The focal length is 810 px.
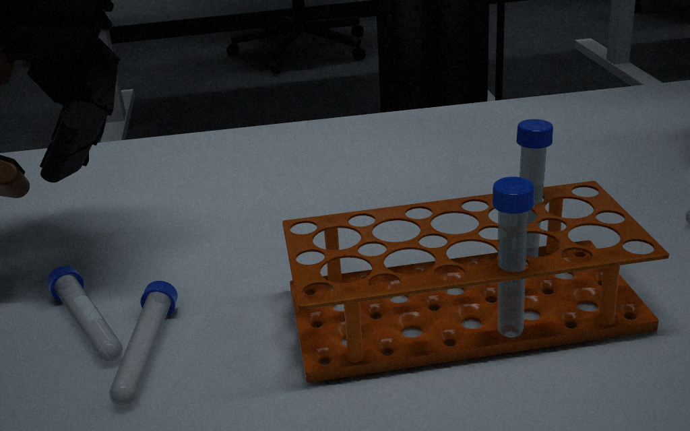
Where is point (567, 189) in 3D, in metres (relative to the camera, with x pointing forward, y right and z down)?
(0.528, 0.145, -0.017)

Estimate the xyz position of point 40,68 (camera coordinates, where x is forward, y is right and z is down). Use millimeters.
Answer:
(571, -214, -104)

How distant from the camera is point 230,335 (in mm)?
499

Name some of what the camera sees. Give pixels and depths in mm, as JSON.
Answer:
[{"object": "blue capped test tube", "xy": [509, 258], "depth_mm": 442}, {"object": "orange test tube rack", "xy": [433, 277], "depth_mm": 445}]

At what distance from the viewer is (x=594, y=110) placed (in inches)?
31.06

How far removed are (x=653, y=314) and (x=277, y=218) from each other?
0.287 m

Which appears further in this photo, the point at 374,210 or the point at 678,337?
the point at 374,210

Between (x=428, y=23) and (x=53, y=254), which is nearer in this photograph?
(x=53, y=254)

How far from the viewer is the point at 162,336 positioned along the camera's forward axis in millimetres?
503

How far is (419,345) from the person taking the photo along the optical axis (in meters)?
0.465

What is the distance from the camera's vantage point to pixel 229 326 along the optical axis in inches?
19.99

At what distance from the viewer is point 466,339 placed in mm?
467

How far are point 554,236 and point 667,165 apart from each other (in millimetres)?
248

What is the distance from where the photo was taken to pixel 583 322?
47.5cm

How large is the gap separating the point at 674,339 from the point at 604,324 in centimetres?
4.1

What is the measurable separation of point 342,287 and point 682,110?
0.485 metres

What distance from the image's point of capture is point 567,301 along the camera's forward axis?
19.49 inches

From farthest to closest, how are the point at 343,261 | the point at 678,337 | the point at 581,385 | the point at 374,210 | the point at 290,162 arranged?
the point at 290,162 > the point at 343,261 > the point at 374,210 > the point at 678,337 > the point at 581,385
